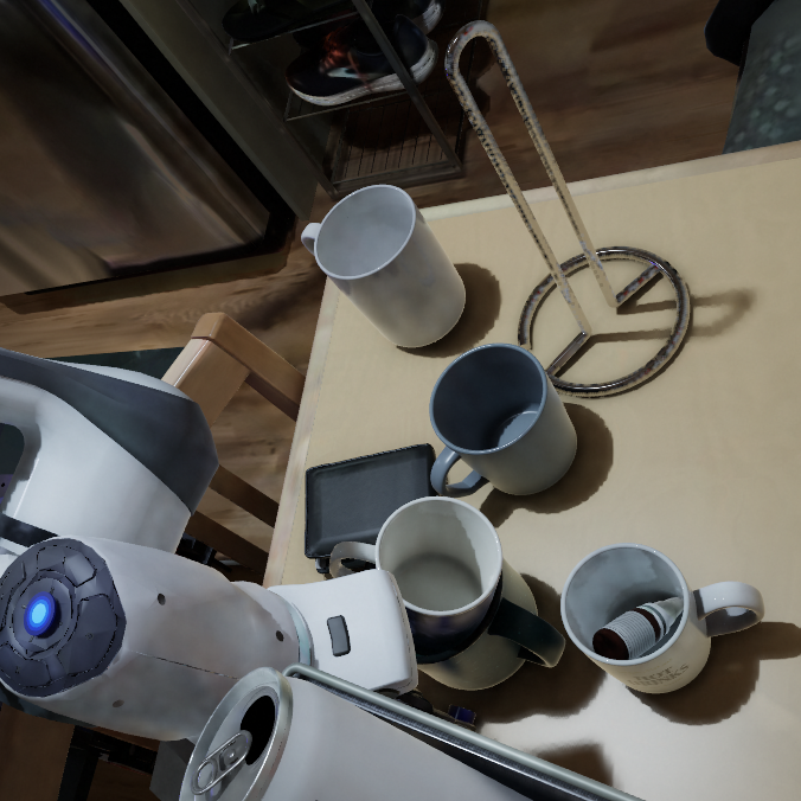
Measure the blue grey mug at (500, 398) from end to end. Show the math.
Physical size ≈ 11.3 cm
Edge pixels: (497, 342), (505, 492)
Size in pixels = √((505 − 497)² + (492 − 342)²) = 150 px
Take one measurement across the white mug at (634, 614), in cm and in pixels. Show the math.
Physical size ≈ 10.3 cm
Edge pixels: (563, 587), (710, 644)
Size in pixels = √((710 − 563)² + (644 − 587)²) = 158 px
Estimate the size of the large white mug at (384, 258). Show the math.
Physical size ≈ 14.0 cm
Edge pixels: (341, 200), (443, 336)
Size in pixels = √((443 − 341)² + (336 − 200)²) = 170 px
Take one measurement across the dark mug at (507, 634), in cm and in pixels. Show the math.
Physical size ≈ 7.9 cm
Edge pixels: (459, 689), (535, 604)
Size in pixels = √((535 − 459)² + (689 − 604)²) = 114 px
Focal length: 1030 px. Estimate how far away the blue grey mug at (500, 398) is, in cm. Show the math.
Distance from the camera = focal length × physical size ÷ size in pixels = 1030 × 11.3 ÷ 150 = 77.6 cm
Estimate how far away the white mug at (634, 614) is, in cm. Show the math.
Distance from the camera = focal length × physical size ÷ size in pixels = 1030 × 10.3 ÷ 158 = 67.1 cm
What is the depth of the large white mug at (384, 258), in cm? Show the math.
Distance from the camera = focal length × physical size ÷ size in pixels = 1030 × 14.0 ÷ 170 = 84.8 cm
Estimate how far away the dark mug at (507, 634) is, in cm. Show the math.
Distance from the camera = focal length × physical size ÷ size in pixels = 1030 × 7.9 ÷ 114 = 71.4 cm
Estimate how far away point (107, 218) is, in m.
2.015
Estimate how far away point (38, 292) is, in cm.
246.1
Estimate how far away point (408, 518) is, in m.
0.654
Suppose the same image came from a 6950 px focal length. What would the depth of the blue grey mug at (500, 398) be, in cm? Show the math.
Distance from the camera = focal length × physical size ÷ size in pixels = 6950 × 11.3 ÷ 150 = 523.6 cm
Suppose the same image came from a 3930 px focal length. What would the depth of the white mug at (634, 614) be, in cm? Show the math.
Distance from the camera = focal length × physical size ÷ size in pixels = 3930 × 10.3 ÷ 158 = 256.2 cm
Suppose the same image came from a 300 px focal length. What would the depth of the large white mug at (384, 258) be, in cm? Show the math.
Distance from the camera = focal length × physical size ÷ size in pixels = 300 × 14.0 ÷ 170 = 24.7 cm
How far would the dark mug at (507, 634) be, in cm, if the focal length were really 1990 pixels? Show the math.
Distance from the camera = focal length × physical size ÷ size in pixels = 1990 × 7.9 ÷ 114 = 137.9 cm
